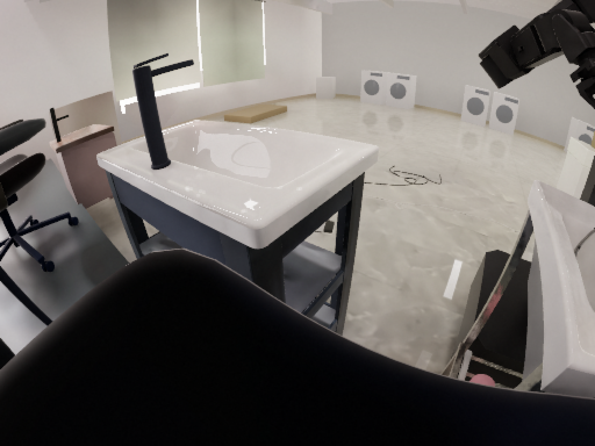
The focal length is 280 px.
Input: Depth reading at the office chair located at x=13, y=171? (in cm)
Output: 71 centimeters
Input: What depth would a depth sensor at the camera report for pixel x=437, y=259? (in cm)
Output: 141 centimeters
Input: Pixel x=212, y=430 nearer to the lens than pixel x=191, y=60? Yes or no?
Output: yes
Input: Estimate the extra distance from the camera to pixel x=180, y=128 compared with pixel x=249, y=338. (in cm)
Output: 65 centimeters
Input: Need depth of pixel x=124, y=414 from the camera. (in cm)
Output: 13 centimeters
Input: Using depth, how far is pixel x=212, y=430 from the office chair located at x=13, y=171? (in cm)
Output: 132 centimeters
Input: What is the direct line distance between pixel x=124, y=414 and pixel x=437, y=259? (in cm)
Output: 157 centimeters
